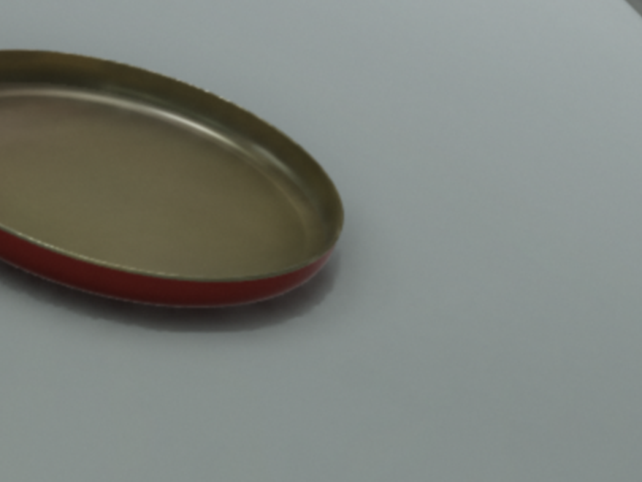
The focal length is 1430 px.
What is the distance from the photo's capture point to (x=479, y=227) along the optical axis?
0.795 ft

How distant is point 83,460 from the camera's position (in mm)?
156

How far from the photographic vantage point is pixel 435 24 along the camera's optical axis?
0.333 metres

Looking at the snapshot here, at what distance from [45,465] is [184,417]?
2.1 centimetres

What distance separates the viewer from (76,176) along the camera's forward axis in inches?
8.33

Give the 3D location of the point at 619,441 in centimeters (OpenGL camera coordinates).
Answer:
(4.1, -2.8, -19.5)

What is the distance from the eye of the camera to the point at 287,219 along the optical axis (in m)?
0.221

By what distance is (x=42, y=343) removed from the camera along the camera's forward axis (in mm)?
173

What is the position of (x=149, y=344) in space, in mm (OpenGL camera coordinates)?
(-22, -13, -180)

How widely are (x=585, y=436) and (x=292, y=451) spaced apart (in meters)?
0.046

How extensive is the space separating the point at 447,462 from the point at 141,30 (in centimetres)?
12.6

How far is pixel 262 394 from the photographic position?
17.8cm

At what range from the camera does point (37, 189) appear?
205 millimetres

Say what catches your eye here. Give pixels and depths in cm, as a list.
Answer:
- gold round lid (113, 221): 20.3 cm
